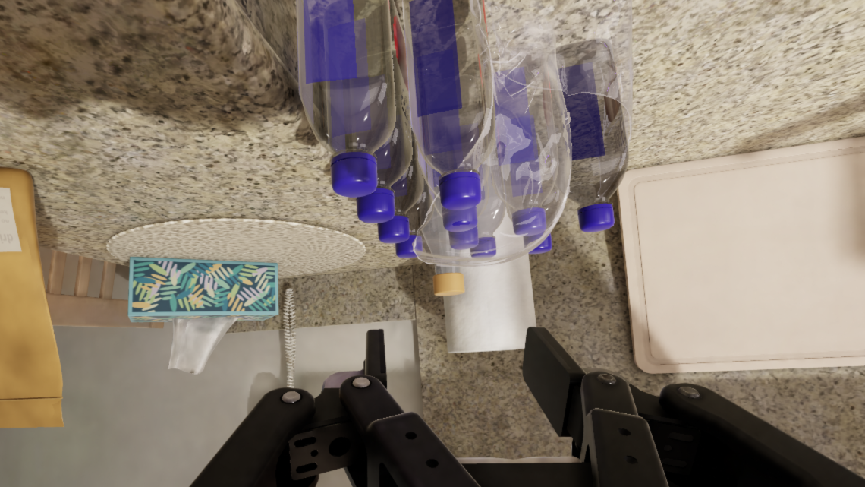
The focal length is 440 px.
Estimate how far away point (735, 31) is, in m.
0.426
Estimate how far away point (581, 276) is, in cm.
80.5
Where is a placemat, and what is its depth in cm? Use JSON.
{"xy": [243, 235], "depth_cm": 59.8}
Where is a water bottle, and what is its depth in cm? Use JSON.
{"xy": [448, 53], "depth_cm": 31.6}
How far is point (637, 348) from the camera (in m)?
0.749
